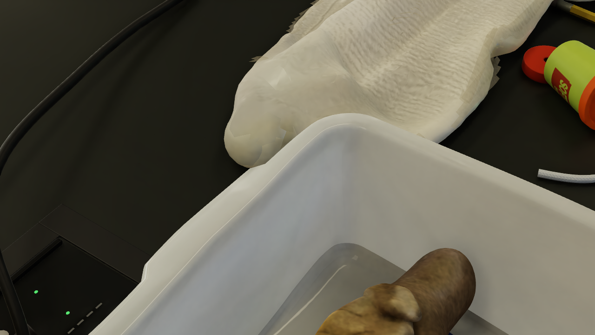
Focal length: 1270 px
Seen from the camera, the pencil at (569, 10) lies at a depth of 98.2 cm.
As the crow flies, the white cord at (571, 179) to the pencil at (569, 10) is 19.1 cm.
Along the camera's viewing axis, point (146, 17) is 93.9 cm out.
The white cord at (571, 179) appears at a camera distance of 84.4 cm.
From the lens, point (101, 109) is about 88.8 cm away.
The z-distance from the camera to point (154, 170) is 84.5 cm.
